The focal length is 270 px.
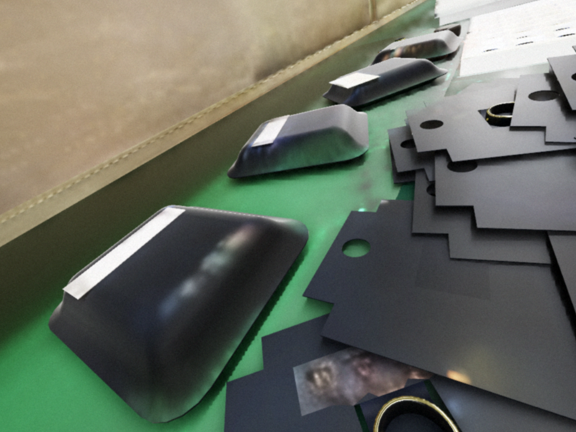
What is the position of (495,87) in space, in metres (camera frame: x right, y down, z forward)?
(0.203, -0.126, 0.260)

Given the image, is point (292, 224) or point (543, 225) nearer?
point (543, 225)

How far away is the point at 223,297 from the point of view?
122 mm

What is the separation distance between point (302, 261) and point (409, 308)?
65 millimetres

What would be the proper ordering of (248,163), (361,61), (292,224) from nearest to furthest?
(292,224)
(248,163)
(361,61)

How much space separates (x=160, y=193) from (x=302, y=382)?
10.57 inches

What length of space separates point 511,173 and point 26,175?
1.640 feet

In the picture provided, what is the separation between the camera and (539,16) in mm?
392

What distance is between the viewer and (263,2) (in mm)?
615

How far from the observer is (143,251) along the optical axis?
0.157 m

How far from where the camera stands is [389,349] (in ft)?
0.306

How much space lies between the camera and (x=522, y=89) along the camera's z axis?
18.3 cm

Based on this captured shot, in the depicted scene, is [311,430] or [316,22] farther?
[316,22]

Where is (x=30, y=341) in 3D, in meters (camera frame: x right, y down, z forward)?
(-0.161, 0.079, 0.167)

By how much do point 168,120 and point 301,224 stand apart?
0.424 meters

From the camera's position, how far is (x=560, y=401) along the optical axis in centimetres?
7.0

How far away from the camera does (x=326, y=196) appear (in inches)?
8.01

